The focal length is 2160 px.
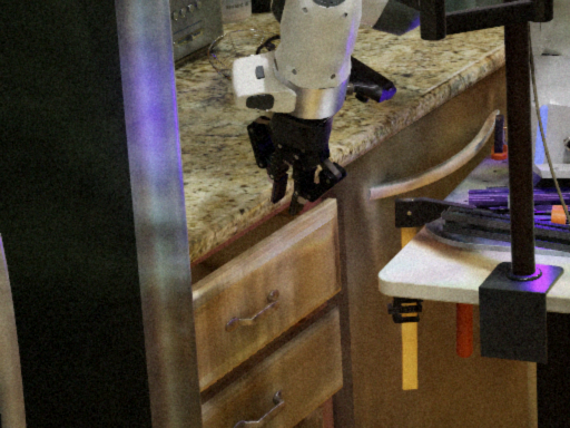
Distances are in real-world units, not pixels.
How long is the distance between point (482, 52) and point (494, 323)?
949mm

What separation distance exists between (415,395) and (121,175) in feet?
3.645

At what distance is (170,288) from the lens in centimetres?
229.5

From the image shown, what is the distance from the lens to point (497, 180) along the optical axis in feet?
9.019

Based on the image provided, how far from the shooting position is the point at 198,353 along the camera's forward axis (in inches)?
101.96

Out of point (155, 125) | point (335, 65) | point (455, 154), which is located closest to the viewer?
point (155, 125)

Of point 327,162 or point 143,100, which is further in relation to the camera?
point 327,162

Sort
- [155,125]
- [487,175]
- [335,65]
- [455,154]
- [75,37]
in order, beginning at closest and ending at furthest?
[75,37], [155,125], [335,65], [487,175], [455,154]

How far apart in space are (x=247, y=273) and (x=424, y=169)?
1.762 ft

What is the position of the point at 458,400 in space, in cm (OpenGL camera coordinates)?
(26.6, -28.7, -332.6)

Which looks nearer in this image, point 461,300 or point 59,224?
point 59,224

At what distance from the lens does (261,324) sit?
2714 millimetres

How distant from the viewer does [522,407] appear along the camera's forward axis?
3566mm

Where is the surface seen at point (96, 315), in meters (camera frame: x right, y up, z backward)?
(-0.190, -0.103, -2.176)

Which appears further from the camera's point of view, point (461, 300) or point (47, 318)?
point (461, 300)

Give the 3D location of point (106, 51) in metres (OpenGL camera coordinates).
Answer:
(-0.177, 0.160, -2.135)

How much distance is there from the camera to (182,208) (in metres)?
2.297

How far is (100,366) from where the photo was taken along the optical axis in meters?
2.193

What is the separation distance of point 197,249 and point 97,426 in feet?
1.407

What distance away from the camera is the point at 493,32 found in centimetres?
339.9

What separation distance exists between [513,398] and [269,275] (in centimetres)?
92.4

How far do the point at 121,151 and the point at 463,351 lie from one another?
0.673m

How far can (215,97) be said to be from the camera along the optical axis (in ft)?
10.325
